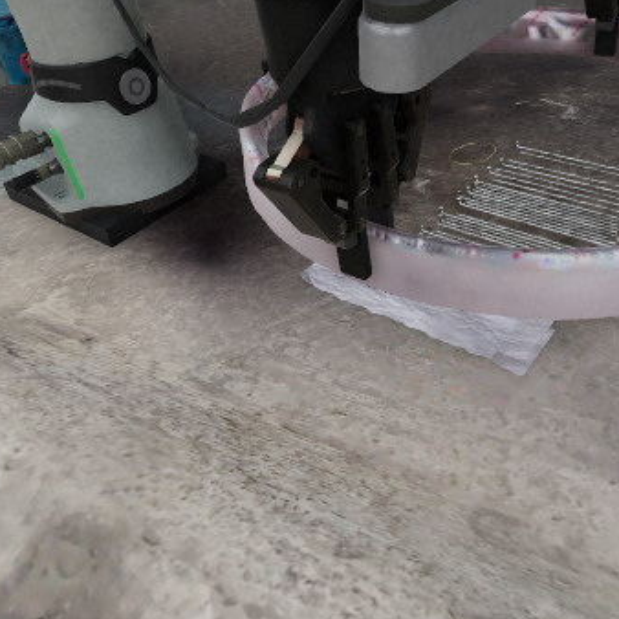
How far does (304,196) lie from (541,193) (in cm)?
41.0

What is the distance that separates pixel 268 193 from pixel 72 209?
0.406 metres

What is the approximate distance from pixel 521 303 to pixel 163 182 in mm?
435

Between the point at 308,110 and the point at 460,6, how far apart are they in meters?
0.097

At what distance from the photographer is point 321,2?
274 millimetres

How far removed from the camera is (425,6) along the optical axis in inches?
8.51

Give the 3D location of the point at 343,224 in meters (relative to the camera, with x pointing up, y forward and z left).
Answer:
(0.048, 0.349, -0.019)

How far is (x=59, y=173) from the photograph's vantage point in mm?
674

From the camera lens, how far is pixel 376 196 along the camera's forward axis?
15.17 inches

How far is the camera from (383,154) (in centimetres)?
35.6

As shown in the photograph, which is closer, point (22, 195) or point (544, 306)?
point (544, 306)

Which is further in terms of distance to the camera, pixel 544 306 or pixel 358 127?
pixel 544 306

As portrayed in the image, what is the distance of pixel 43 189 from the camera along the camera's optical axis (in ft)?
2.266

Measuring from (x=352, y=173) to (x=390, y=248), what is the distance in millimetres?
57

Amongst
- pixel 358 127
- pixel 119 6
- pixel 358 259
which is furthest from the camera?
pixel 119 6

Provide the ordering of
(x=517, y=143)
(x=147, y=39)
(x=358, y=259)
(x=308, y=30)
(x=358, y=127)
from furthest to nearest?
(x=517, y=143) > (x=147, y=39) > (x=358, y=259) > (x=358, y=127) > (x=308, y=30)

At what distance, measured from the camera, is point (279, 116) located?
1.940ft

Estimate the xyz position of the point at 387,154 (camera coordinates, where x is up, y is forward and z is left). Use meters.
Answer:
(0.089, 0.355, -0.045)

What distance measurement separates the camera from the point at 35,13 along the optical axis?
0.560 metres

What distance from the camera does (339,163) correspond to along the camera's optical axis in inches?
13.21

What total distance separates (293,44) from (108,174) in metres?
0.407

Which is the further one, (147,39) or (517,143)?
(517,143)

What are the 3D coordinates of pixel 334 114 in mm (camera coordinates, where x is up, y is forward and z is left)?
(100, 319, -13)
